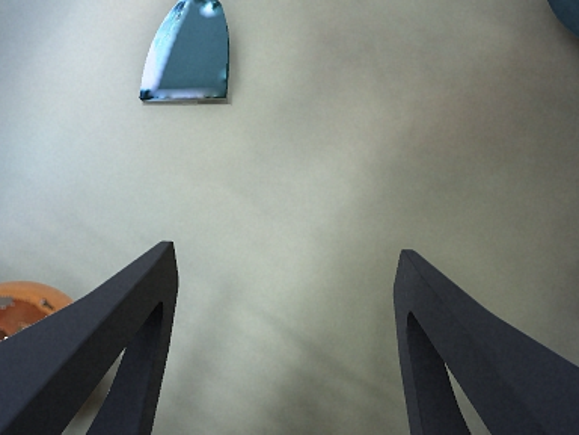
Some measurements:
Query: What distance along the pointing axis separates the jaws from the point at 193,46?
A. 9.6 cm B. 38.8 cm C. 19.3 cm D. 4.8 cm
Result: A.
Query: Verify: TCP axis passes within 3 cm of the point at 193,46.
A. Yes B. No
Result: B.
Query: how far to the point at 23,298 from the fingertips
A. 7.8 cm B. 15.4 cm
Result: A.
